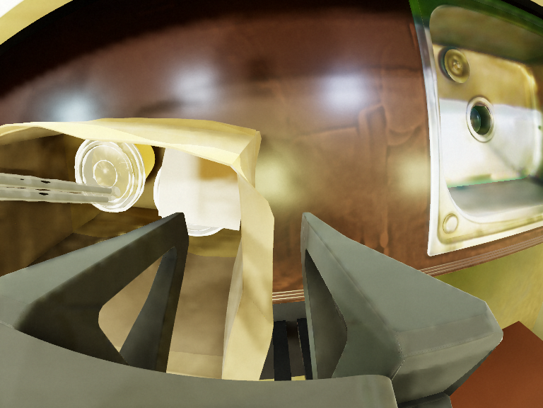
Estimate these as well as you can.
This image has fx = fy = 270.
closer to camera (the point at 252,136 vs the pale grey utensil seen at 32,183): The pale grey utensil seen at 32,183.
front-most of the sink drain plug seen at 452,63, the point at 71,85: The point at 71,85.
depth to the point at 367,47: 307 mm.
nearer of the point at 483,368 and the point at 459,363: The point at 459,363.
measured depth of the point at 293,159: 339 mm.
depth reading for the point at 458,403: 970 mm.
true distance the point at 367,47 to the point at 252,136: 223 mm.
